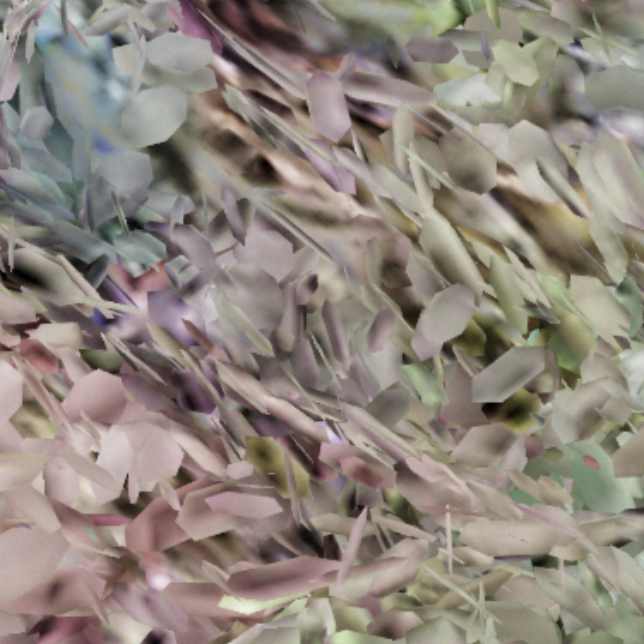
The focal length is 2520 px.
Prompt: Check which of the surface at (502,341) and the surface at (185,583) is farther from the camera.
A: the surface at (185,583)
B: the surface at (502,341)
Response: B

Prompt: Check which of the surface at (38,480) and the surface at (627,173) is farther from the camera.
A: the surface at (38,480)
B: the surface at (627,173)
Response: B

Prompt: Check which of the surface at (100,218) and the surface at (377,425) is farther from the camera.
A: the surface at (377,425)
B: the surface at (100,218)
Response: B

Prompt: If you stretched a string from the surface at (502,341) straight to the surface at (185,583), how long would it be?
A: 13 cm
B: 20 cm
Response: A

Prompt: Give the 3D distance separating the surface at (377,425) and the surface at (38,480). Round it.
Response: 7 cm

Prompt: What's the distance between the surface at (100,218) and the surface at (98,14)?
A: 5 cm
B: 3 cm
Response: A

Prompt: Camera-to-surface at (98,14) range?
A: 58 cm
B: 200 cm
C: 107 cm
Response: A

